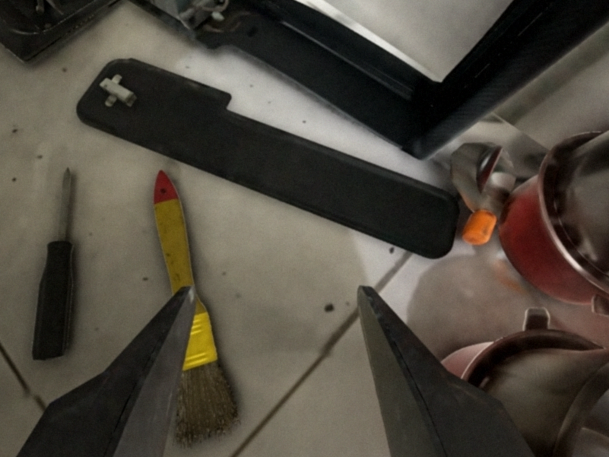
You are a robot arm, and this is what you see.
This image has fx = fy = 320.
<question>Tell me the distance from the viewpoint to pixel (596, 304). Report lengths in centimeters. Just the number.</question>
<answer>22.2</answer>
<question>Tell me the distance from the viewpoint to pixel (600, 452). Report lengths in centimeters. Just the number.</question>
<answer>17.4</answer>
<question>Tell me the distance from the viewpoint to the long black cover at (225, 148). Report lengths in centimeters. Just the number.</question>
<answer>26.3</answer>
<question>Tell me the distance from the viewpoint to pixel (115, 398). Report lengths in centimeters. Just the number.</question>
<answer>4.8</answer>
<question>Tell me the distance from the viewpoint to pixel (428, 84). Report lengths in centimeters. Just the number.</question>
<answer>28.7</answer>
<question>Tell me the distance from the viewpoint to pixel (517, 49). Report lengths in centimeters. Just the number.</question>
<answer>17.9</answer>
